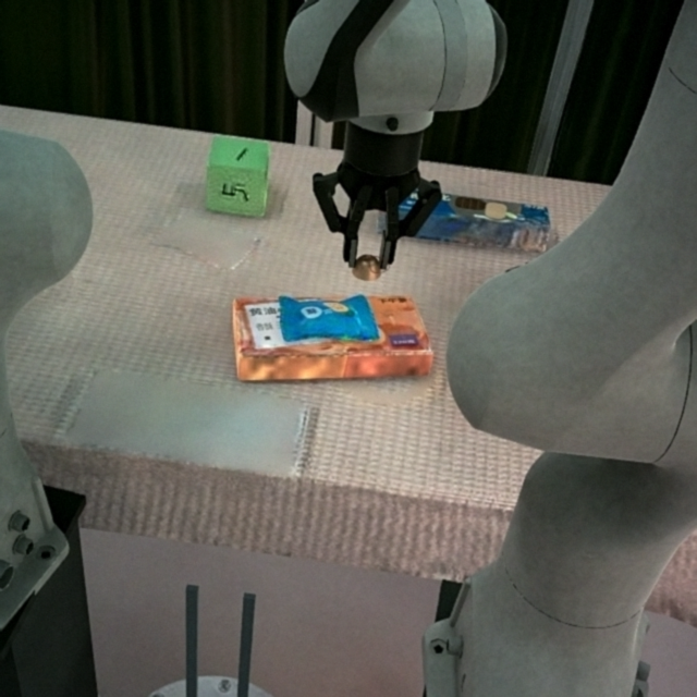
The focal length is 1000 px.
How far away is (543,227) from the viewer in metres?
1.265

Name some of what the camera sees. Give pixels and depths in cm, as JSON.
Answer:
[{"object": "small gold bell", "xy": [363, 267], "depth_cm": 105.6}, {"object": "green number cube", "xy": [237, 178], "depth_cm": 124.6}, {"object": "orange cookie box", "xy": [399, 353], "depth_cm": 106.3}, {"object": "blue wrapped snack packet", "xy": [305, 323], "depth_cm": 106.1}, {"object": "blue cookie package", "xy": [523, 225], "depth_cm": 126.4}]

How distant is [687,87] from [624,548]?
0.304 meters

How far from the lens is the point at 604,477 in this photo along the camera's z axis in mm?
663

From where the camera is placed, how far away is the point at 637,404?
560mm

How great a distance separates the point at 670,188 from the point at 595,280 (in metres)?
0.067

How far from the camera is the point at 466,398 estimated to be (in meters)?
0.588

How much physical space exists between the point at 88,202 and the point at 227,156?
0.605 meters

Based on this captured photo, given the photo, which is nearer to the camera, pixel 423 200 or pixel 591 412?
pixel 591 412

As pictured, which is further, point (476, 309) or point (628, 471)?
point (628, 471)

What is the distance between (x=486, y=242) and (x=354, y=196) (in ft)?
1.063

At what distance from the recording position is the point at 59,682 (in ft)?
3.292

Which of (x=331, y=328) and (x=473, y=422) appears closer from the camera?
(x=473, y=422)

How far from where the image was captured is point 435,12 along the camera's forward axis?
2.594 feet

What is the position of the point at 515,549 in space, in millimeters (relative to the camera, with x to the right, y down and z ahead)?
(118, 142, 709)

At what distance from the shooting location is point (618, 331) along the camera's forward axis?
53.3cm

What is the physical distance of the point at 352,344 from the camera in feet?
3.486

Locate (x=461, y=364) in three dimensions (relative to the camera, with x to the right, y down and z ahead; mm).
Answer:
(66, 9, 586)
